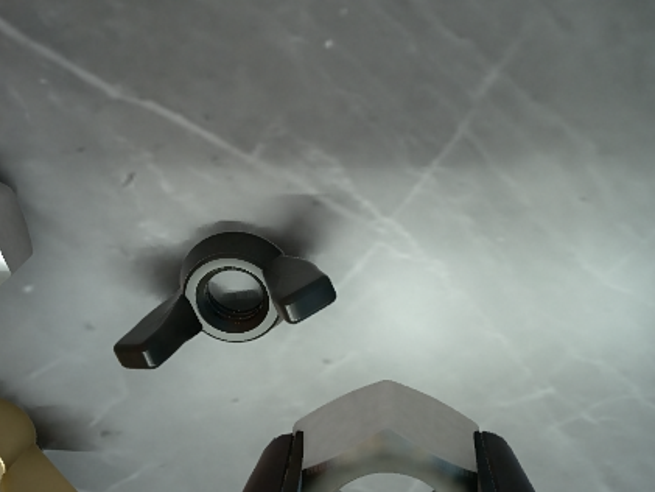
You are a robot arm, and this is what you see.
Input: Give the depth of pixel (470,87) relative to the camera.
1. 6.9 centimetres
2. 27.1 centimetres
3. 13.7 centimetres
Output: 3.
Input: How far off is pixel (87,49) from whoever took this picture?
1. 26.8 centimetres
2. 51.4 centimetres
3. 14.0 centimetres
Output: 3.
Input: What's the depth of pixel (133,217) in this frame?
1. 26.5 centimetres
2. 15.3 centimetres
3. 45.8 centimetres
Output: 2.
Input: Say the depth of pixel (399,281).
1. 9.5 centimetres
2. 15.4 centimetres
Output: 2.
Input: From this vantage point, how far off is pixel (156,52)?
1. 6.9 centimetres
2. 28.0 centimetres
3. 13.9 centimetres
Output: 3.
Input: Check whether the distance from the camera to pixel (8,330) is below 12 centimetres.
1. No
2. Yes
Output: 1.
